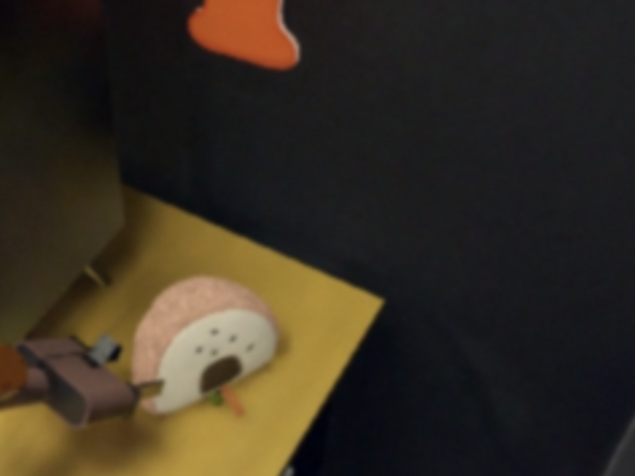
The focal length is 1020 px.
From the viewpoint of this photo, the spot at pixel (x=4, y=213) is 1.2 m away.
The camera is separated from the pink plush toy near (x=232, y=329) by 1.4 m.
The spot at pixel (x=318, y=318) and the pink plush toy near (x=232, y=329) are 0.2 m apart.
Going straight from the spot at pixel (x=4, y=213) to the spot at pixel (x=232, y=396) covers 0.4 m.
The depth of the spot at pixel (x=176, y=321) is 1.4 m.
Weighing the spot at pixel (x=240, y=375) against the spot at pixel (x=4, y=65) for camera distance, the nearer is the spot at pixel (x=4, y=65).
The spot at pixel (x=240, y=375) and the spot at pixel (x=4, y=65) sit about 0.6 m from each other.
